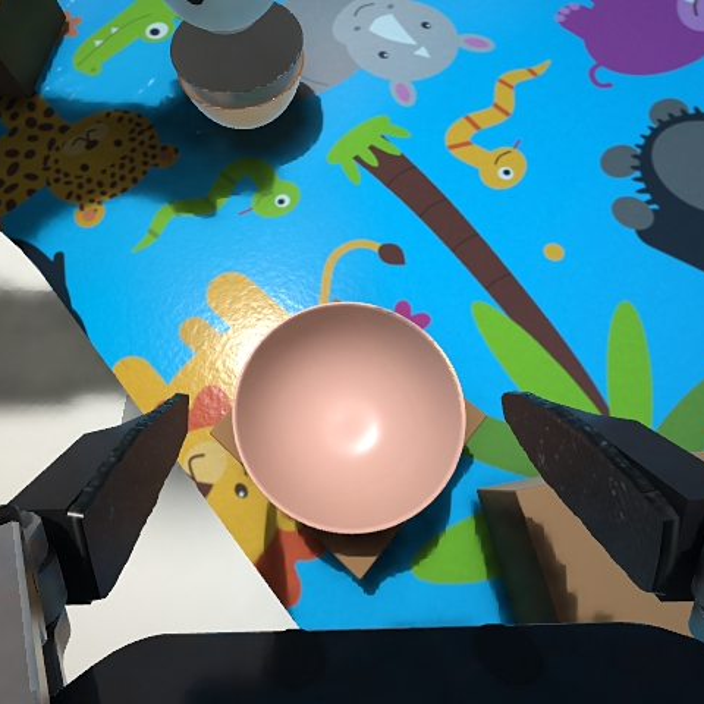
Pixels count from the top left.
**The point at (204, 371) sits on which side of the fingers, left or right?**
Left

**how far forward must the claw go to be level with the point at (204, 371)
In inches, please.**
About 3.6 inches

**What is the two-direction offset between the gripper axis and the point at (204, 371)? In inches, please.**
Left 2.7 inches, down 1.0 inches

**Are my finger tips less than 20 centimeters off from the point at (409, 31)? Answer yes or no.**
No

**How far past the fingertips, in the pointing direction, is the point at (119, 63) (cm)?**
About 22.5 centimeters

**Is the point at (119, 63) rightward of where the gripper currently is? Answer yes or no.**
No

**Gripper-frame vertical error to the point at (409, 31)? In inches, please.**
Up 7.3 inches

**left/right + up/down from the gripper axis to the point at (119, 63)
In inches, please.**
Left 6.0 inches, up 6.5 inches

